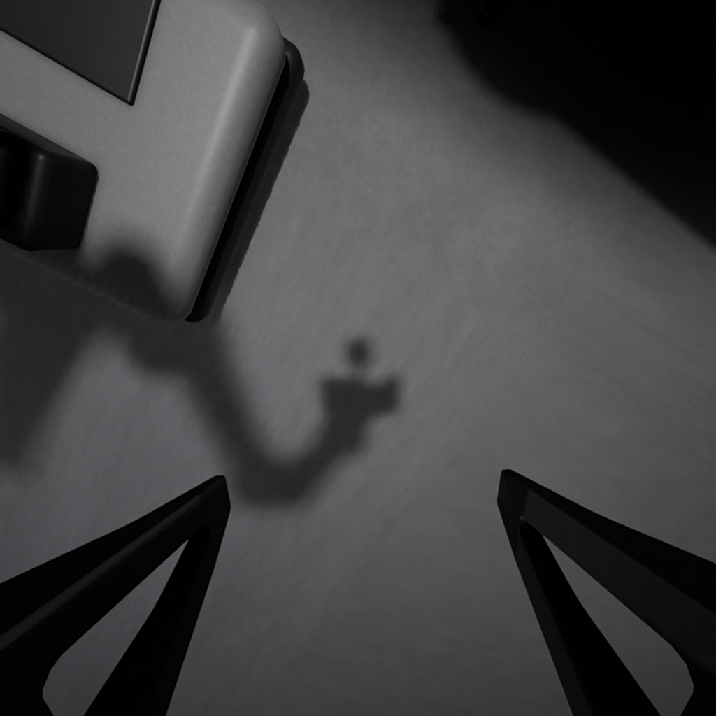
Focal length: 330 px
* **point (x=155, y=46) z-depth (cm):** 41.7
* **spatial distance point (x=101, y=122) to point (x=270, y=103) (cm):** 23.2
* **point (x=139, y=54) distance from point (x=72, y=49) (cm):** 8.3
* **point (x=139, y=54) range from camera (cm):** 41.5
* **point (x=56, y=205) vs point (x=270, y=103) nearer:** point (x=56, y=205)
* **depth to point (x=101, y=122) (cm):** 44.6
* **camera depth of point (x=72, y=49) (cm):** 41.3
* **camera range to point (x=22, y=129) (cm):** 42.3
